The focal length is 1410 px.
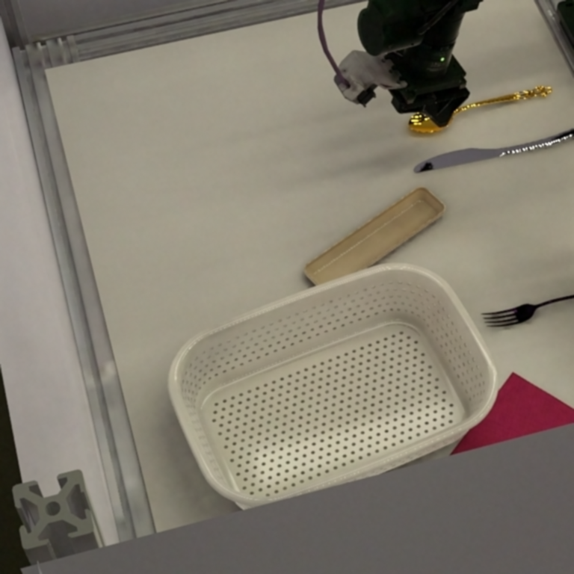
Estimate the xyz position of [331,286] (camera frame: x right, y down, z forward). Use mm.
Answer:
(52, 0, 1652)

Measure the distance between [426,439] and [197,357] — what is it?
0.285m

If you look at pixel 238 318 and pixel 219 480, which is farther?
pixel 238 318

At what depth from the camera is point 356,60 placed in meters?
1.710

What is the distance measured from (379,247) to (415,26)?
29.6cm

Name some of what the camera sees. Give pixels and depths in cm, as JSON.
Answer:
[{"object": "beige utensil tray", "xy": [403, 221], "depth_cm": 180.7}, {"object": "gold utensil", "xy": [420, 122], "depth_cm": 189.5}, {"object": "white plastic basket", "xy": [210, 464], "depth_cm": 153.9}, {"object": "black fork", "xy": [519, 311], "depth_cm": 172.8}, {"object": "silver knife", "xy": [439, 160], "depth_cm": 186.1}]

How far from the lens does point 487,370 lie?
1.588 metres

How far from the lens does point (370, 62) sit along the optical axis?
1716mm

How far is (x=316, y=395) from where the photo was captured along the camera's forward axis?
5.476 ft

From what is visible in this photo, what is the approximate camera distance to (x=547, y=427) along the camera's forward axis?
1.641m

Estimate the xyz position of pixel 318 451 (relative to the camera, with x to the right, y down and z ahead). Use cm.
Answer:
(3.7, 19.0, 162.9)

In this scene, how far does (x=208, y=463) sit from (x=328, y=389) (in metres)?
0.208

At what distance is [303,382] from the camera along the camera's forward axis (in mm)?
1680

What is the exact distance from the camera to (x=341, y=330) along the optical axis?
5.601 feet

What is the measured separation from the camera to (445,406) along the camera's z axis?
1656 millimetres

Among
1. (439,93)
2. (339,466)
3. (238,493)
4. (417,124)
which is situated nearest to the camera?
(238,493)

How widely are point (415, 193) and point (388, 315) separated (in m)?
0.190

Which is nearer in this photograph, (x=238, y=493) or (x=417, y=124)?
(x=238, y=493)
